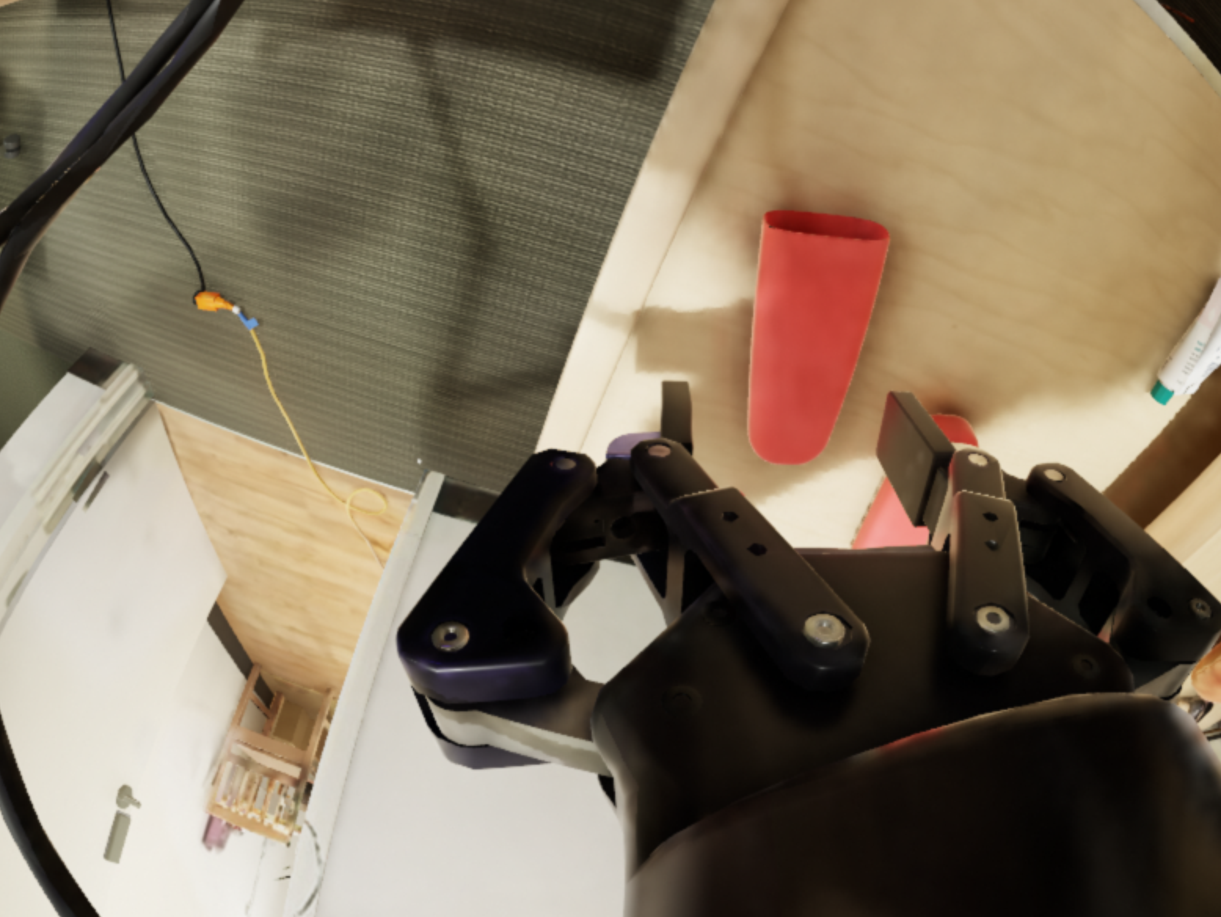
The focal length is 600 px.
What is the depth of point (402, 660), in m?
0.07
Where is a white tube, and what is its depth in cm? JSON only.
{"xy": [1176, 368], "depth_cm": 21.3}
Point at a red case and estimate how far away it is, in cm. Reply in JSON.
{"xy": [816, 266], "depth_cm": 18.4}
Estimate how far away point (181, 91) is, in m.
0.70
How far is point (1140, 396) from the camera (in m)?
0.24
